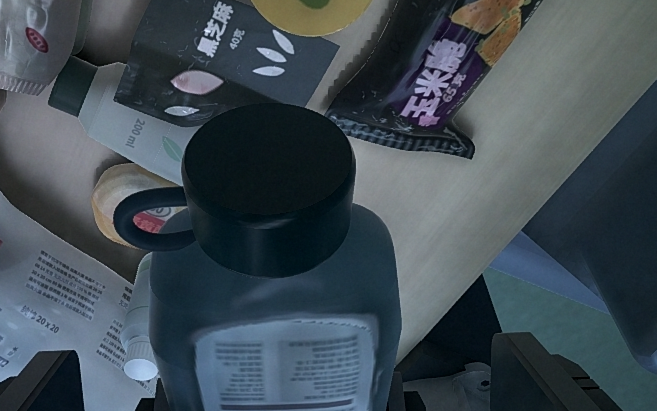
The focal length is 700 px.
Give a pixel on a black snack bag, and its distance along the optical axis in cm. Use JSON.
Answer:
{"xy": [463, 27], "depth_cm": 39.9}

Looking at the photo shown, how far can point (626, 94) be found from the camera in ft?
1.553

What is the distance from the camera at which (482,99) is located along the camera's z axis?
46.9 cm

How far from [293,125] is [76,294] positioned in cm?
37.3

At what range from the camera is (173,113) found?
41.3cm

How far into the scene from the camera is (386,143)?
0.471 meters

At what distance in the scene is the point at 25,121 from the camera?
45.8cm

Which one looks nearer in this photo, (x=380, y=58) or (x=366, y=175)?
(x=380, y=58)

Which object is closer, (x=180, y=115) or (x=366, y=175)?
(x=180, y=115)

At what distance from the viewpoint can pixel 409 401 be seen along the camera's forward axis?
0.711 ft

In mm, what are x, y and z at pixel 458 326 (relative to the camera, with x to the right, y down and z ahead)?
(127, 118, 687)

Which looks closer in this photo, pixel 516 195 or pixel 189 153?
pixel 189 153

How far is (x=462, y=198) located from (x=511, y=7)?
0.162 m

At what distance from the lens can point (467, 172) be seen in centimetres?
50.4

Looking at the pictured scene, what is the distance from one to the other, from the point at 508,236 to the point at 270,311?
41.7 centimetres

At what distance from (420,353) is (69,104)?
0.353 metres

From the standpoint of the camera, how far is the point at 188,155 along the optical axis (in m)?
0.144

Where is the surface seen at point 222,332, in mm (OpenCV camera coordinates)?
(-24, 29, 158)
